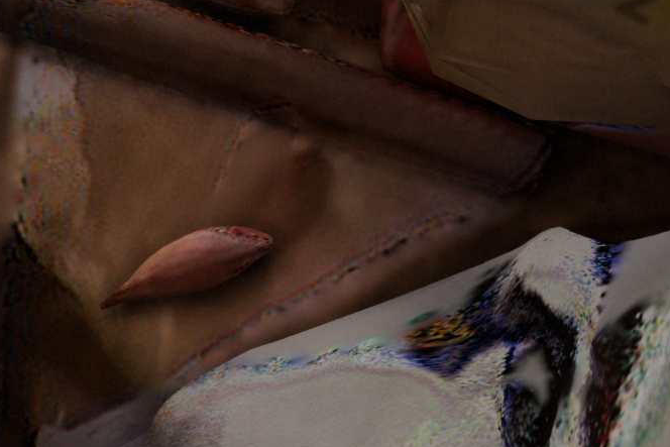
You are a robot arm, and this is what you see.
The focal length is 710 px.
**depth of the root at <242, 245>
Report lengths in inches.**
14.4

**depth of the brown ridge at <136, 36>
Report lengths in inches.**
15.9

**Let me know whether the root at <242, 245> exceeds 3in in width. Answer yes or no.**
No

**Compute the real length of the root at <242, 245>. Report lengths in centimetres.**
9.1

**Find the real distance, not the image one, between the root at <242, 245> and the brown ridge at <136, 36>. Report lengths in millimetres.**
133

